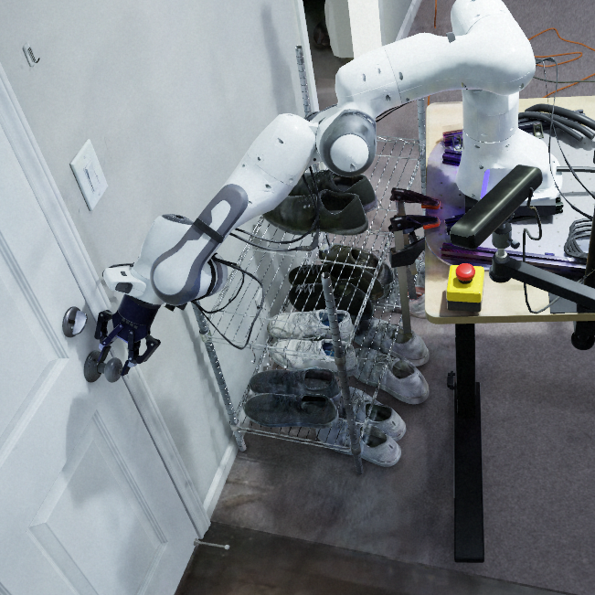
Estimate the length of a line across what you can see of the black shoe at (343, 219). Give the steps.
Actual size ≈ 12.5 cm
Edges: (343, 192), (343, 235)
Size in pixels = 235 - 192 = 43 px
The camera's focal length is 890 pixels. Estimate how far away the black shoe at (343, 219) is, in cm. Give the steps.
Depth = focal length × actual size / size in pixels = 890 × 12.5 / 43 = 258.7 cm
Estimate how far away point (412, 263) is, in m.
1.950
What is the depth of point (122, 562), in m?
2.161
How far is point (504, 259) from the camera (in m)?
1.256
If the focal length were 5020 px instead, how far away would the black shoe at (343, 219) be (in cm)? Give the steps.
Depth = focal length × actual size / size in pixels = 5020 × 12.5 / 43 = 1459.3 cm
